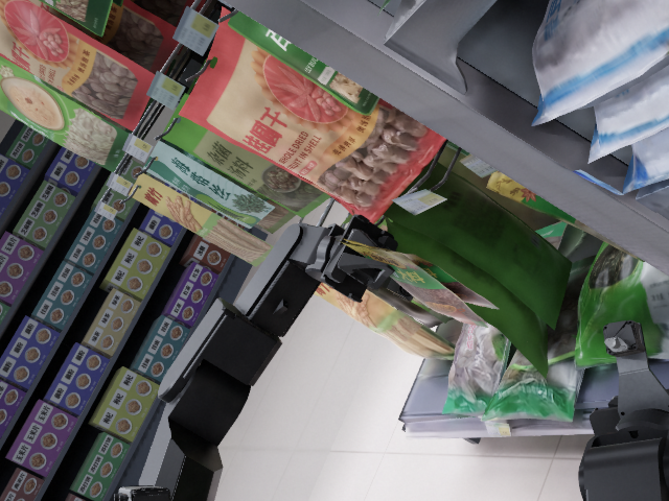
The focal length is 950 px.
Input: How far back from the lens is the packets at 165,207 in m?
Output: Roughly 1.85 meters.
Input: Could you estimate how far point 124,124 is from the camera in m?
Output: Roughly 1.59 meters.
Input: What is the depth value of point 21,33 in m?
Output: Roughly 1.39 meters.
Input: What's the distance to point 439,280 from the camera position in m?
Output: Roughly 1.15 meters.
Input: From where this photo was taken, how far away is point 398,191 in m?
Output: Roughly 1.32 meters.
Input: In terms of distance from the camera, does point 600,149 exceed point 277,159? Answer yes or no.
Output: No.
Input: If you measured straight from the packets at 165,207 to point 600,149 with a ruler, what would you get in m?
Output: Roughly 1.23 meters.
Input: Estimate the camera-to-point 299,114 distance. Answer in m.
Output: Roughly 1.24 meters.
